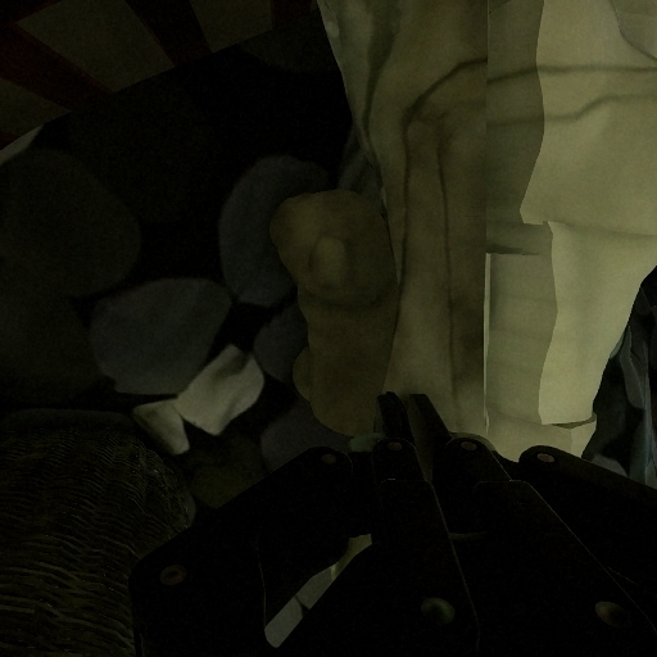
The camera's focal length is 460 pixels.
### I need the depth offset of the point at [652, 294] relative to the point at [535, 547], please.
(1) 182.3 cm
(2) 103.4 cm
2

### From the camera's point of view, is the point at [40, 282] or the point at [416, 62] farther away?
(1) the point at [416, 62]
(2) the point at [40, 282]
2

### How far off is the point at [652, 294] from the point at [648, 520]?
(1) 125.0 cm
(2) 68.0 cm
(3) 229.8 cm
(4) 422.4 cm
1

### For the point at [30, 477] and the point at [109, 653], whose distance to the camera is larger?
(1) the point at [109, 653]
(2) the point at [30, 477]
2

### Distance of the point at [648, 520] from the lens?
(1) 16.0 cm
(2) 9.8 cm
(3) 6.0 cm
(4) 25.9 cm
2

